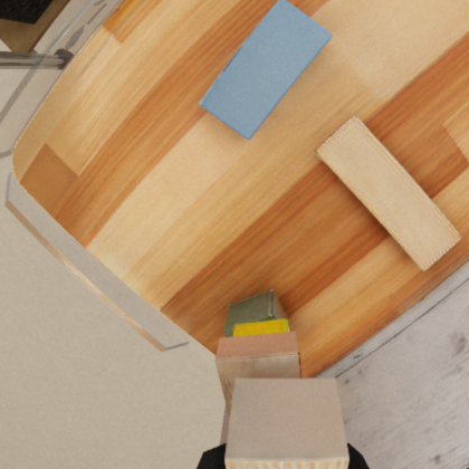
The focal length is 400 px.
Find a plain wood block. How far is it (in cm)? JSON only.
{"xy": [354, 166], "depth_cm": 20.0}
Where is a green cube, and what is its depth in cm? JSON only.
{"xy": [238, 313], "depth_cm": 22.4}
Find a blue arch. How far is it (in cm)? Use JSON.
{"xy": [255, 72], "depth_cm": 16.1}
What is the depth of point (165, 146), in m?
0.203
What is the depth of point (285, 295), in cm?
23.7
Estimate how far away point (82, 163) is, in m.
0.205
